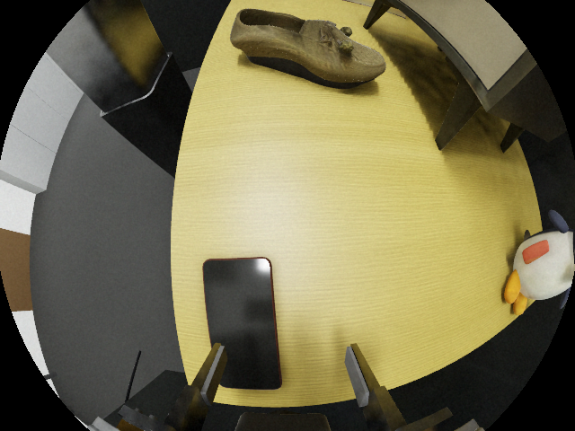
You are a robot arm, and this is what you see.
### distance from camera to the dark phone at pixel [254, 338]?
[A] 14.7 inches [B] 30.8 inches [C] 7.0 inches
C

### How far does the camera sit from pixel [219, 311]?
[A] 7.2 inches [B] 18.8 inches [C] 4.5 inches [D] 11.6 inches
A

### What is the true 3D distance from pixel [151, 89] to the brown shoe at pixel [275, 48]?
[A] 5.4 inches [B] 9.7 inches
B

